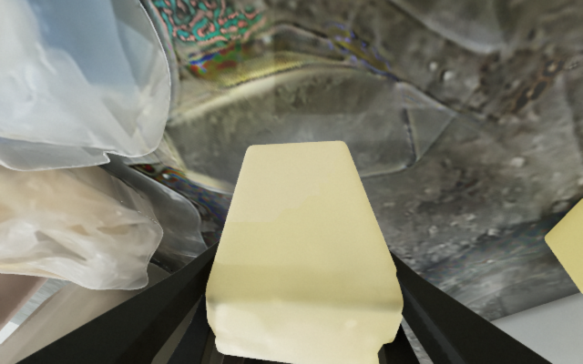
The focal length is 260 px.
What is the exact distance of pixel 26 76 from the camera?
147 mm

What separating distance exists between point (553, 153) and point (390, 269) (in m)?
0.182

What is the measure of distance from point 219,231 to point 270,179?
201 millimetres

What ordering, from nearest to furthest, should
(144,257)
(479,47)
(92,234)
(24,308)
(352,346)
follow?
(352,346) < (479,47) < (92,234) < (144,257) < (24,308)

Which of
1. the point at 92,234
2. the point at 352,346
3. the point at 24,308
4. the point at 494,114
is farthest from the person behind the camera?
the point at 24,308

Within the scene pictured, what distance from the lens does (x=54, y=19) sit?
146mm

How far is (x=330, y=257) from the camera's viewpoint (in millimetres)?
83

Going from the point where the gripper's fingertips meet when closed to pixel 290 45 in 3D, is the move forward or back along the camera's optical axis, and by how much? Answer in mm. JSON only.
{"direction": "forward", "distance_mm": 44}

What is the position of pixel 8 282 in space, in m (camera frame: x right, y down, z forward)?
(-0.428, 0.152, 0.386)

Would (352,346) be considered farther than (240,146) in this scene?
No

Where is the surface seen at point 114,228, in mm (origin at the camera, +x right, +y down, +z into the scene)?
(-168, 45, 242)

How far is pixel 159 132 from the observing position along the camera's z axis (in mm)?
212

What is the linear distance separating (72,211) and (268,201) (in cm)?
22.6

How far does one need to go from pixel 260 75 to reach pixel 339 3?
0.210ft

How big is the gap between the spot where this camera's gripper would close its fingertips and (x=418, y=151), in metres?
0.129

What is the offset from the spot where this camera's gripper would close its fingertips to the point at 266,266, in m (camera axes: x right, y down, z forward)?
(-0.011, -0.002, -0.032)

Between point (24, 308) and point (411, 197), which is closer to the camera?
point (411, 197)

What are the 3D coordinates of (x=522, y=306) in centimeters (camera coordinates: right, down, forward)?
(26.0, 14.0, 28.8)

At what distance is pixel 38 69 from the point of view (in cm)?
14.9

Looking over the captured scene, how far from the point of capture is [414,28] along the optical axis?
0.143 m

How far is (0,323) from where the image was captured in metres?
0.384

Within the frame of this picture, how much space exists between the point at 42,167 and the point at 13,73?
0.094 meters

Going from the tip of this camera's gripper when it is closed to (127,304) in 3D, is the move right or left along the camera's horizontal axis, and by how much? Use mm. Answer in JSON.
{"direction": "left", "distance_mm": 44}

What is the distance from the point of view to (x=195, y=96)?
0.629ft

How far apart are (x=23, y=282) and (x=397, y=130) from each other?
0.582 metres

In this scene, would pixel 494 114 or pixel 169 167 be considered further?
pixel 169 167

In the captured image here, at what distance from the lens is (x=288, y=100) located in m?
0.182
